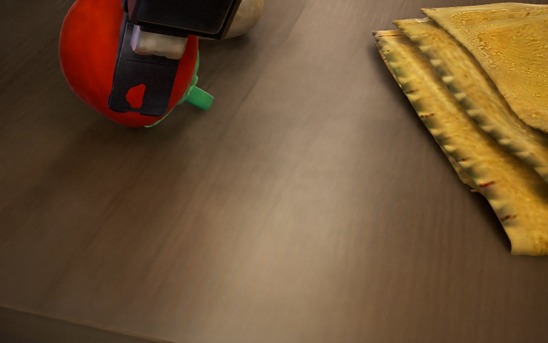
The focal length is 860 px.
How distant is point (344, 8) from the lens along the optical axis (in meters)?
0.461

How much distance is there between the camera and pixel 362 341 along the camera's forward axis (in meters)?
0.241

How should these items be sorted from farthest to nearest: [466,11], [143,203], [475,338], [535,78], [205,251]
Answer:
1. [466,11]
2. [535,78]
3. [143,203]
4. [205,251]
5. [475,338]

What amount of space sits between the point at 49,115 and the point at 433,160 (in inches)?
5.97

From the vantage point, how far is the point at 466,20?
0.395m

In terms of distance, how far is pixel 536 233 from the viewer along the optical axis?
0.282 m

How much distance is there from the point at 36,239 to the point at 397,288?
4.49 inches

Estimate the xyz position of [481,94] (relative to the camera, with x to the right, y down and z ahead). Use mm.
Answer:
(85, -31, 351)

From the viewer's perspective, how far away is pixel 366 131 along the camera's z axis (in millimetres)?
346

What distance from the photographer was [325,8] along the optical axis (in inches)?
18.11

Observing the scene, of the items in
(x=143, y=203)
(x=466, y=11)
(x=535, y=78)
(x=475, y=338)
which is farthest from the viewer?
(x=466, y=11)

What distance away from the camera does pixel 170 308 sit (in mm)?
248

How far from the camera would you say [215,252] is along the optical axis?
0.893 feet

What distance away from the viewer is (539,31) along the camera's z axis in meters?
0.379

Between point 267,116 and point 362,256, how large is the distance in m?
0.096

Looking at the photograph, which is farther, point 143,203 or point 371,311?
point 143,203

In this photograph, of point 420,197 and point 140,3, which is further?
point 420,197

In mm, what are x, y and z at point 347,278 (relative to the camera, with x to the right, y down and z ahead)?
(22, 33, 265)

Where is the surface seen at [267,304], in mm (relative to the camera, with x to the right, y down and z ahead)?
(-2, 39, 252)

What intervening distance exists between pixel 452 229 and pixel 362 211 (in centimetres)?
3.1

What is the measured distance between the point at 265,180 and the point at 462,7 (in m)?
0.170

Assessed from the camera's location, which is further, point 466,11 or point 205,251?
point 466,11
